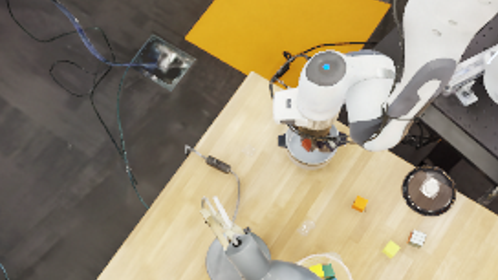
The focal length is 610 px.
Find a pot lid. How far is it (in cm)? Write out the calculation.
Position in the image: (440, 189)
Edge pixels: (400, 191), (455, 191)
Size in pixels = 455 - 400 = 55 px
Actual size ≈ 12.2 cm
Distance from the camera = focal length · actual size / size in pixels = 610 · 12.2 / 55 = 135.3 cm
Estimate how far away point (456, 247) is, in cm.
137.3
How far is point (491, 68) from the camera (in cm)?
134.5
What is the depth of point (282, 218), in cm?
142.6
